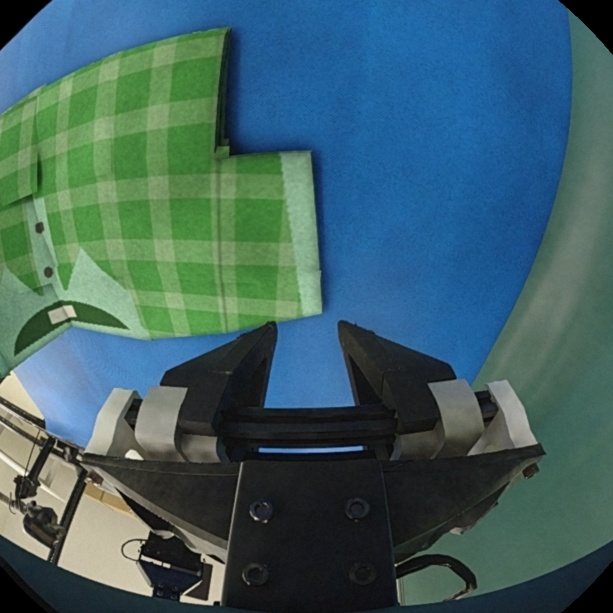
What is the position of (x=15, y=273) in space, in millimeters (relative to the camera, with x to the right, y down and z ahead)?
(-228, -26, 127)

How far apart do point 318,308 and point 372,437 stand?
4.47 inches

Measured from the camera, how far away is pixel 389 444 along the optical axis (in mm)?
81

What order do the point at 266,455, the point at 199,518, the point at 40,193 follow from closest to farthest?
the point at 199,518 < the point at 266,455 < the point at 40,193

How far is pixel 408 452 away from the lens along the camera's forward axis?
66 millimetres

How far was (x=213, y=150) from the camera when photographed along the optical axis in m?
0.123

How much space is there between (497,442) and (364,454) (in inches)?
2.02

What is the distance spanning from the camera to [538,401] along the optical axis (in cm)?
17.6

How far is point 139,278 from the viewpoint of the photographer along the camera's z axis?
167mm

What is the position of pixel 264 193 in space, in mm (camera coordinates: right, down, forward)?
(-23, -62, 140)

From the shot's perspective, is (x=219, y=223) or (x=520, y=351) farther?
(x=520, y=351)

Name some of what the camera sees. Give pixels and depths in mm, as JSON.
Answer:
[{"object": "green cloth", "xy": [133, 210], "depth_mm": 139}]

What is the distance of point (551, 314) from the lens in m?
0.159

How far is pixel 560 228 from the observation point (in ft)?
0.451

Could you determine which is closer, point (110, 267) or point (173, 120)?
point (173, 120)

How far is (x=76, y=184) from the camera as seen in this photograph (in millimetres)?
124

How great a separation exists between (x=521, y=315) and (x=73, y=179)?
0.352 m

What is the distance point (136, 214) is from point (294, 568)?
0.591 ft
